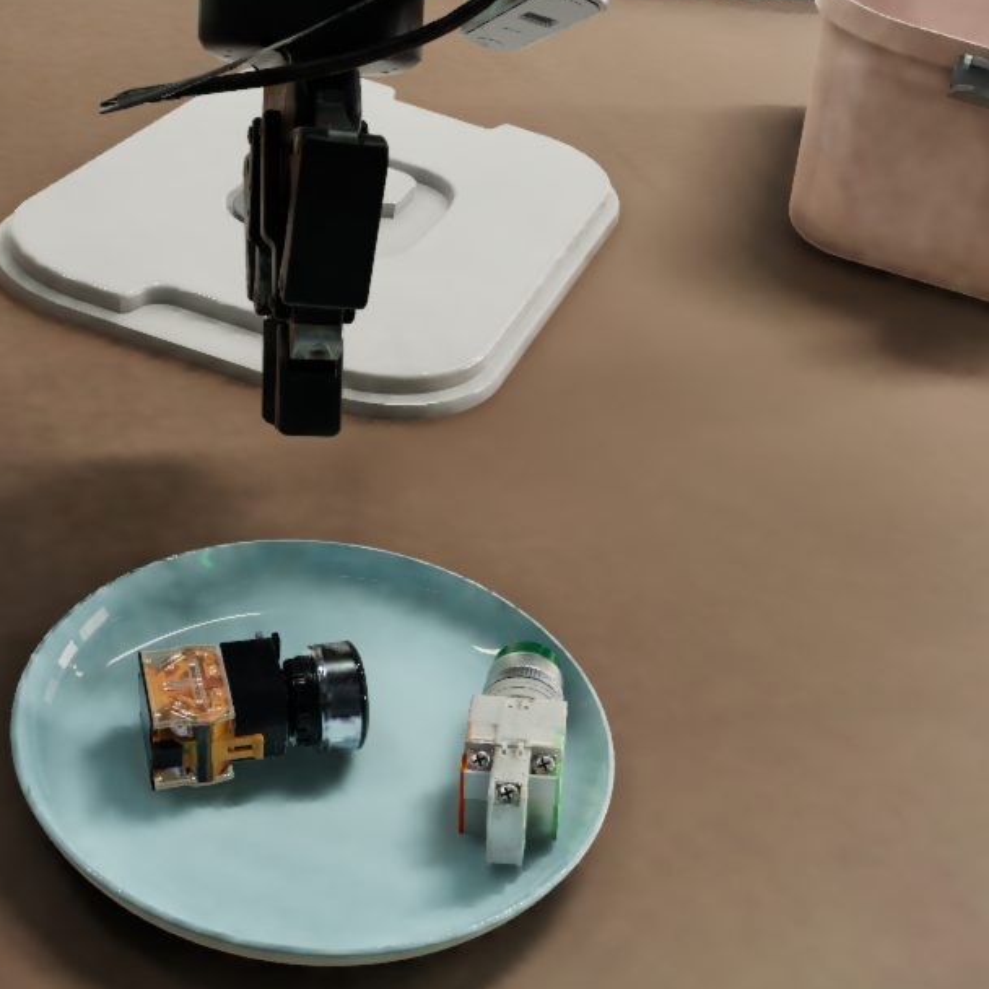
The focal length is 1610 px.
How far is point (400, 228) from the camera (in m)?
0.820
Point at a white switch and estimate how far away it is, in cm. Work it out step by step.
Position in the image: (529, 703)
Opposite edges: (463, 749), (564, 757)
Size in pixels = sqrt((564 - 463)**2 + (757 - 749)**2) = 101 px
True size ~ 3.1 cm
Depth = focal length * true size / size in pixels = 1610 * 3.1 / 101 = 49.4 cm
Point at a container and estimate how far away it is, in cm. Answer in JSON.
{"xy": [955, 87], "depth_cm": 81.3}
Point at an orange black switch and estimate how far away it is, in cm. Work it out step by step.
Position in the image: (215, 721)
Opposite edges: (141, 723), (367, 686)
Size in pixels = sqrt((367 - 141)**2 + (723 - 686)**2) = 229 px
True size ~ 6.7 cm
Depth = focal length * true size / size in pixels = 1610 * 6.7 / 229 = 47.1 cm
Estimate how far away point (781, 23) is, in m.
1.290
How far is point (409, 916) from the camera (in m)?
0.468
